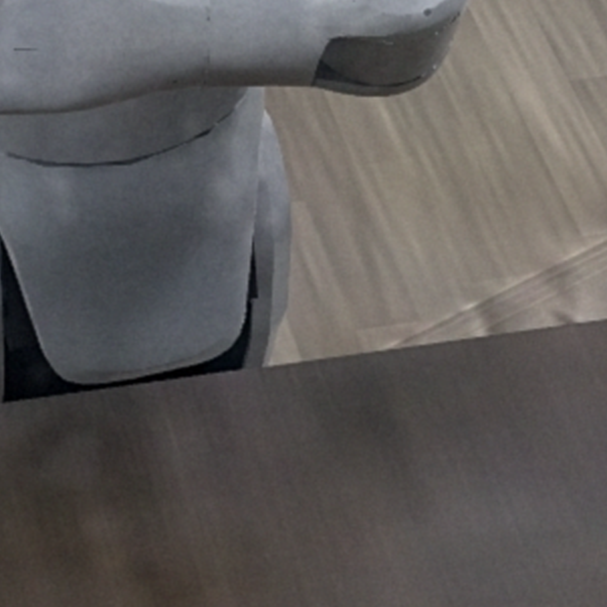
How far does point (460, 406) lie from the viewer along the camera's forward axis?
306.9cm

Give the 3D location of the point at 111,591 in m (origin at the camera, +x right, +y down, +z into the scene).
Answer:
(-0.122, 0.184, 2.901)

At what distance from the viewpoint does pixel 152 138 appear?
3.057 m

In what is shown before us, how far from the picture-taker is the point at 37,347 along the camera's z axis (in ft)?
11.517

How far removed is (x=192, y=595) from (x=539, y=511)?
0.780 ft

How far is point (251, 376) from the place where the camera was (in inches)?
122.60

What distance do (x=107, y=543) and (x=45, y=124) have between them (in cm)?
29.5

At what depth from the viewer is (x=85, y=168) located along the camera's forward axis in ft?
10.048

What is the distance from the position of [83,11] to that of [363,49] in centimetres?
17.8

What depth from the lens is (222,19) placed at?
277.2cm

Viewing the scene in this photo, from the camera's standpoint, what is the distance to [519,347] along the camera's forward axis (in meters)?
3.129

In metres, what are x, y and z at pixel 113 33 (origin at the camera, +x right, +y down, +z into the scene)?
(-0.115, -0.163, 2.760)

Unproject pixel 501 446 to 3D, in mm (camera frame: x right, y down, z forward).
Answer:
(131, 95, 3024)

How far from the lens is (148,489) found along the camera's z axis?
9.845 feet

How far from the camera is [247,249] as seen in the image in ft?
10.306
